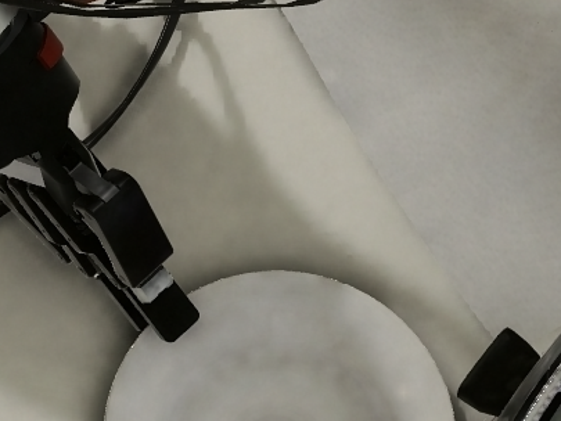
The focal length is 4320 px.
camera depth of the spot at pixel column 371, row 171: 2.2 m
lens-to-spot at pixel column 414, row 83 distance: 2.2 m
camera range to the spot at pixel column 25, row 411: 2.1 m
